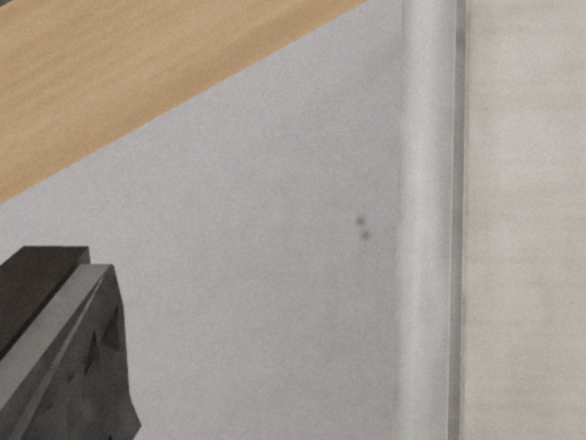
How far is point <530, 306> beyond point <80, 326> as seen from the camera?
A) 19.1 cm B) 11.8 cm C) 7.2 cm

C

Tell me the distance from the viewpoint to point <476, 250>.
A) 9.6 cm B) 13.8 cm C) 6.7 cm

B

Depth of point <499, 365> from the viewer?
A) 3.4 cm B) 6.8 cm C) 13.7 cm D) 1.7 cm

C

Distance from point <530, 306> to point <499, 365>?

0.8 cm

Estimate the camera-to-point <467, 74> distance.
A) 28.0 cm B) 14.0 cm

B

